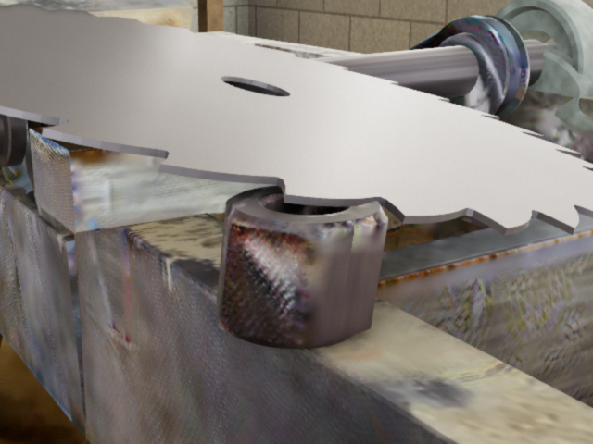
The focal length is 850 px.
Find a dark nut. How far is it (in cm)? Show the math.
Location: (285, 277)
Endpoints: (220, 258), (377, 282)
Size in pixels = √((377 - 220)² + (282 - 258)²) = 159 px
True size ≈ 4.1 cm
Depth = focal length × true size / size in pixels = 850 × 4.1 / 159 = 21.9 cm
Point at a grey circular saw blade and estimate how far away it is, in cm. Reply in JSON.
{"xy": [401, 163], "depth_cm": 27.8}
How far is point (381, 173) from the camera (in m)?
0.26
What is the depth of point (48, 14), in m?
0.42
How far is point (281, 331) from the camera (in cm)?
21.6
